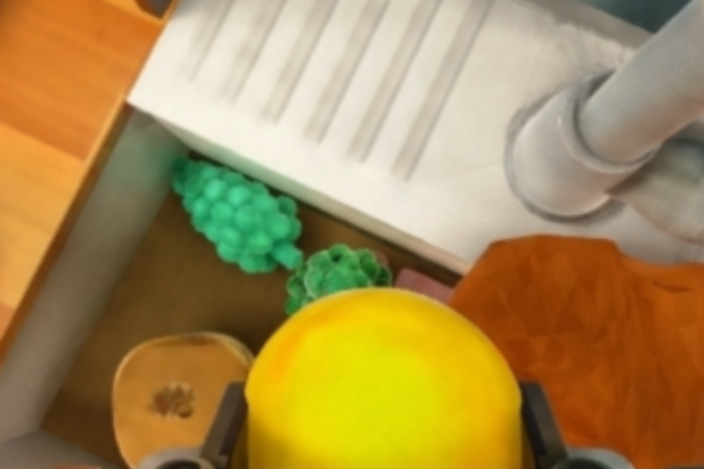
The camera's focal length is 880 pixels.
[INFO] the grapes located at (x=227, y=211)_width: 36 millimeters
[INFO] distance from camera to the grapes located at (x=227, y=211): 402 millimeters
